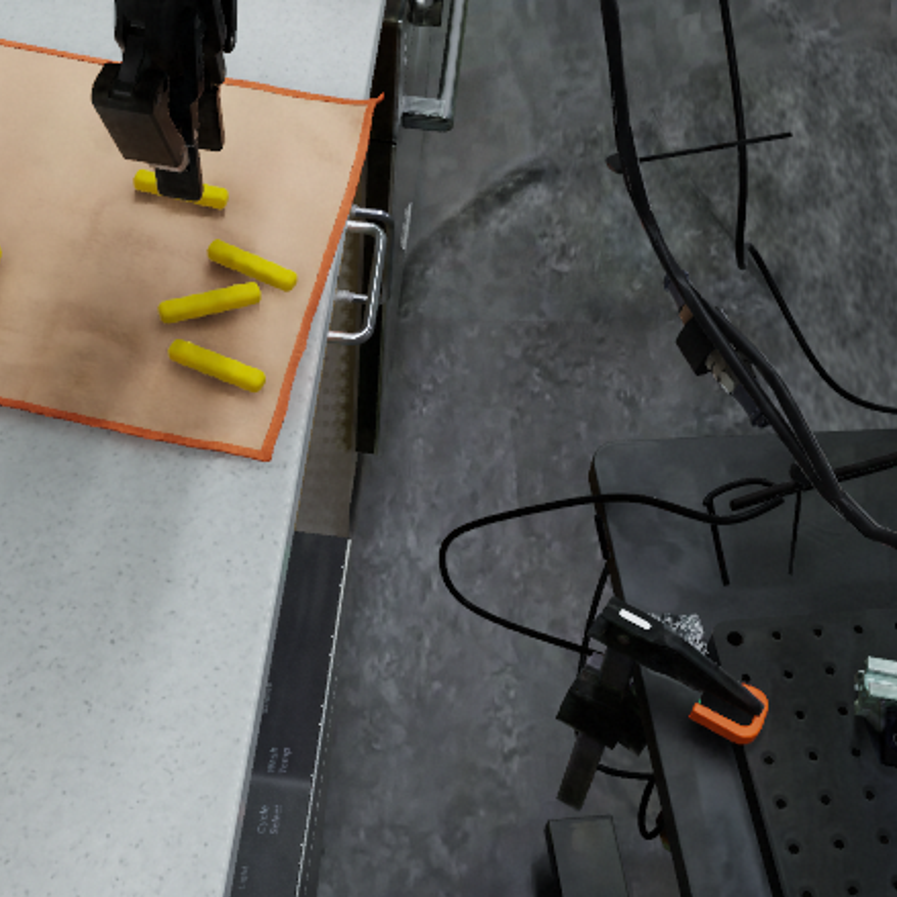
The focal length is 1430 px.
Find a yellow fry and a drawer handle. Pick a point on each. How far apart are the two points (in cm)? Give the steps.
Yellow fry: pixel (215, 297), depth ≈ 76.1 cm
Drawer handle: pixel (379, 266), depth ≈ 95.5 cm
Gap in the image plane ≈ 8.8 cm
Depth gap = 95.5 − 76.1 = 19.4 cm
Distance = √(gap in the image plane² + depth gap²) = √(8.8² + 19.4²) = 21.3 cm
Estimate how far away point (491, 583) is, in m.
1.73
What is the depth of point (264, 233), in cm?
80.4
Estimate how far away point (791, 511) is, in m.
0.90
